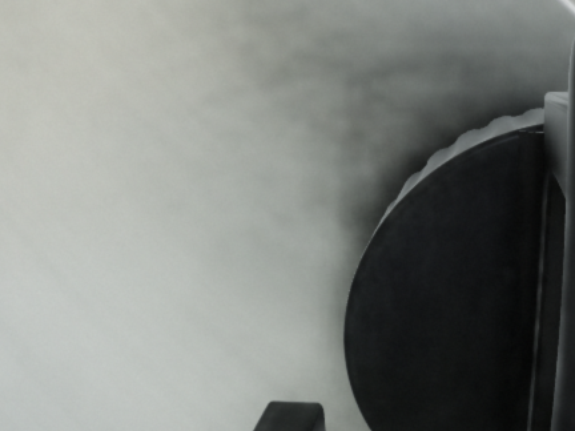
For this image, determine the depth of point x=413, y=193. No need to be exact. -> Close to 9 centimeters.
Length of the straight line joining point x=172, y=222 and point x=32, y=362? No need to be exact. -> Around 5 centimeters.
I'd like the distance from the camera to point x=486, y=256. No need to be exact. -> Its depth is about 8 centimeters.
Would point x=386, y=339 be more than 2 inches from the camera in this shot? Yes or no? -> Yes
